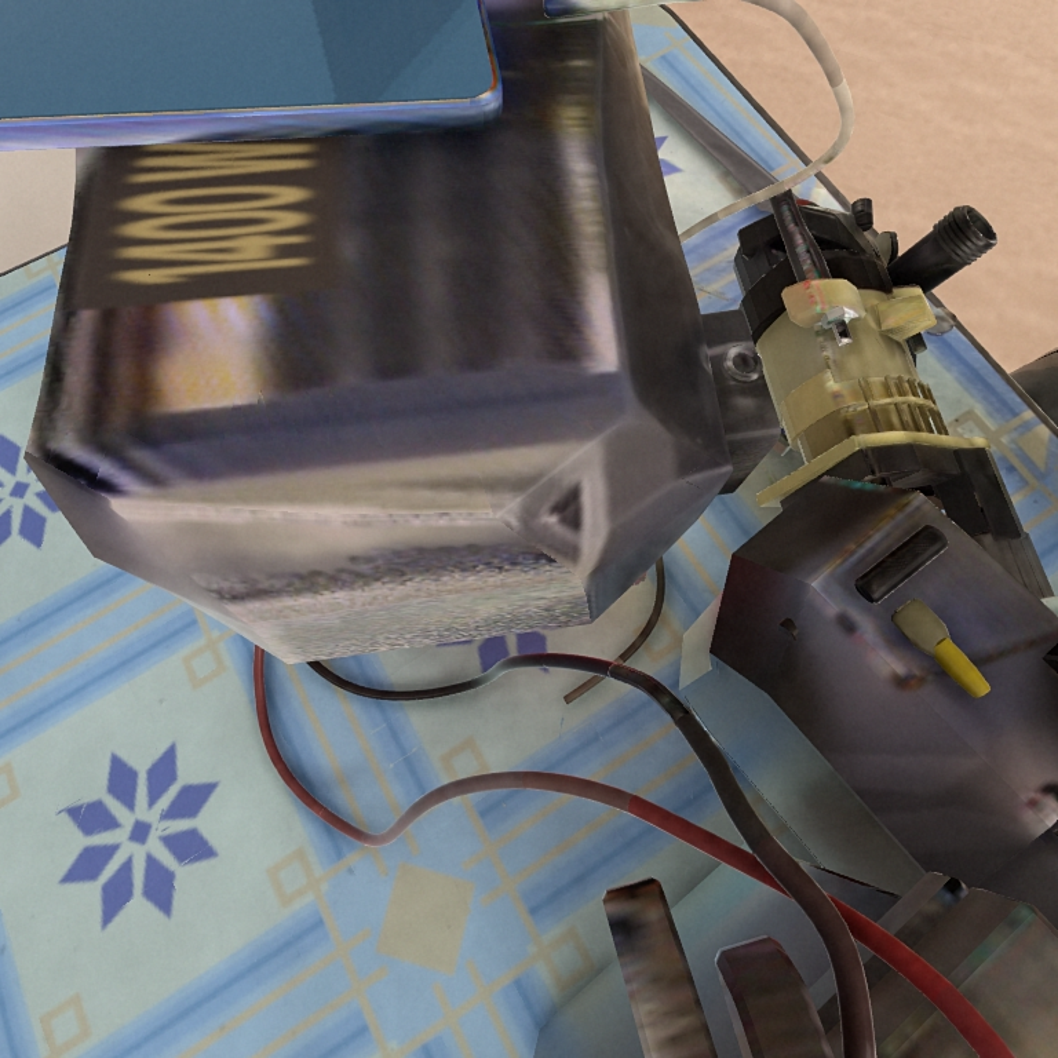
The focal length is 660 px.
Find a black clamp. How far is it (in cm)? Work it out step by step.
Pixel: (635, 930)
Endpoints: (625, 984), (688, 965)
Apparent size = sqrt((688 - 625)^2 + (984 - 965)^2) = 66 px
Actual size ≈ 1.1 cm
Distance from the camera = focal length * actual size / apparent size = 660 * 1.1 / 66 = 11.0 cm
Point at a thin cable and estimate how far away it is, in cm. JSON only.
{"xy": [805, 26], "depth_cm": 19.3}
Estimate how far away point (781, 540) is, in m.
0.207
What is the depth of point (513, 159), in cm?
16.4
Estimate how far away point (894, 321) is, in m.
0.286
